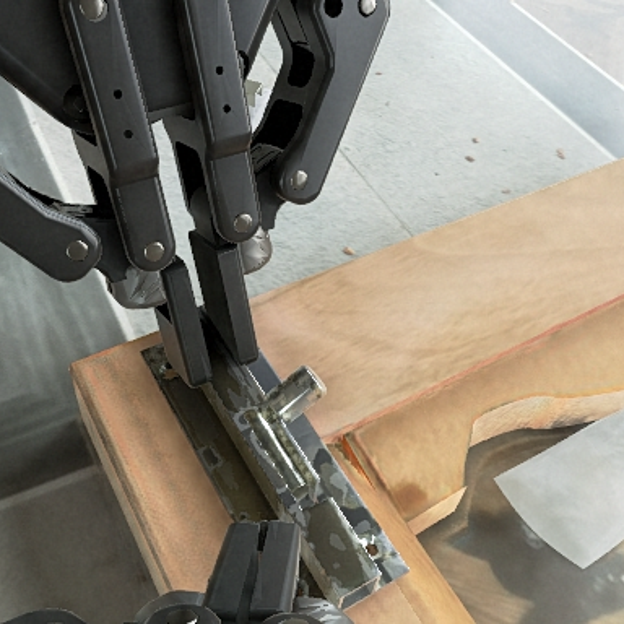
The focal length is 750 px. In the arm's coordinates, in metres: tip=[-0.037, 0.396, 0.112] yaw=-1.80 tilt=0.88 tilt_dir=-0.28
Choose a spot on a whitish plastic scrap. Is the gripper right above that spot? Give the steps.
Whitish plastic scrap: at (587, 485)
Going straight down, the gripper lands at: (259, 611)
Error right in the picture ≈ 0.098 m
Error up in the picture ≈ 0.056 m
Picture right, in the arm's axes = (cos(yaw), sin(yaw)) = (cos(-1.80), sin(-1.80)) = (-0.227, -0.974)
Picture up, in the arm's axes = (-sin(yaw), cos(yaw)) = (0.974, -0.227)
Move = error right * picture right + error up * picture up = 0.098 * (-0.227, -0.974) + 0.056 * (0.974, -0.227) = (0.032, -0.108) m
Target = tip + move = (-0.037, 0.396) + (0.032, -0.108) = (-0.005, 0.288) m
Distance to move = sqrt(0.032^2 + (-0.108)^2) = 0.113 m
Lined up (within 0.02 m)? 0.113 >= 0.02, so no
